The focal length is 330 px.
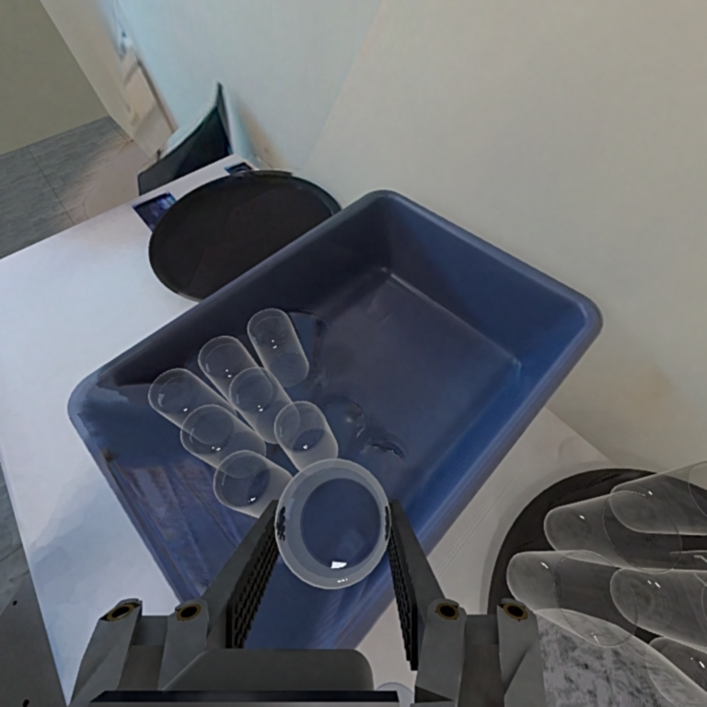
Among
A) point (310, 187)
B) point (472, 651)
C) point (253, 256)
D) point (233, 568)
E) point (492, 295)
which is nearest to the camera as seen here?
point (472, 651)

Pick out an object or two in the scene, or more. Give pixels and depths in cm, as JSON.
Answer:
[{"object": "tall glass", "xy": [638, 540], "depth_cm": 31.9}]

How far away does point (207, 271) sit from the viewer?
61.6cm

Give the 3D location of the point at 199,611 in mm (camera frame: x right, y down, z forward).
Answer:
(-42, 70, 88)

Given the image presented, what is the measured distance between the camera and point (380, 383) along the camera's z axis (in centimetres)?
49.2

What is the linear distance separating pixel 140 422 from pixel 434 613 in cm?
42.4

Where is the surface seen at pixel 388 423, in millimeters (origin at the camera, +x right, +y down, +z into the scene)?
(50, 100, 461)

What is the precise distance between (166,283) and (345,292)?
0.322m

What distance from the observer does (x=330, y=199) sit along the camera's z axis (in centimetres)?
69.3

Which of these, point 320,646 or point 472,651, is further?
point 320,646

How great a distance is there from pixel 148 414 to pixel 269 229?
0.425m

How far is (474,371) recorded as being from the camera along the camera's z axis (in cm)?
49.6

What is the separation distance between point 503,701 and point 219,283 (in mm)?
627

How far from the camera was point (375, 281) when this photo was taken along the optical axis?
59.2 cm

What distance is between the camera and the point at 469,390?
18.95 inches

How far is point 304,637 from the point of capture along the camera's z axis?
0.293 meters

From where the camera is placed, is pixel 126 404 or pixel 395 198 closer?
pixel 126 404

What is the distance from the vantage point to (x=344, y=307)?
56.4 centimetres
